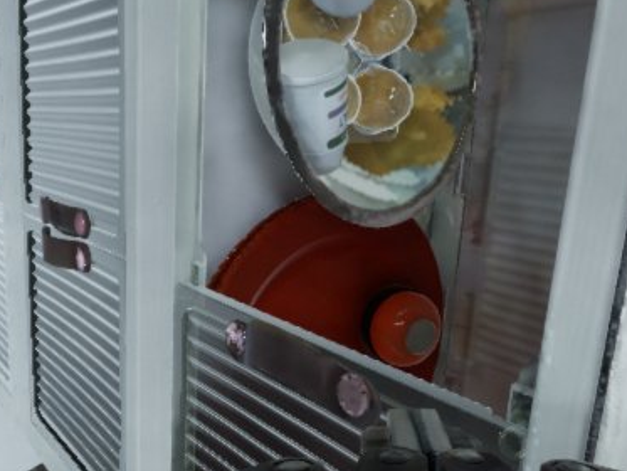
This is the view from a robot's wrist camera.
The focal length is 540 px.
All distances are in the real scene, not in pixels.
Can you measure the point at column 626, row 426 to the point at column 599, row 423? 7 millimeters
Going by depth from the camera, is the point at column 392, row 145 the nearer one relative to the point at column 395, row 412? Write 1 for yes and 0 for no. 0
Is the point at column 490, row 254 further back in the scene than the point at column 602, row 14? Write 1 for yes and 0 for no. 1
How far from the camera would you say the point at column 599, row 423 is? 129 millimeters
Tell me the distance from the viewpoint to the point at column 626, row 426. 124 millimeters
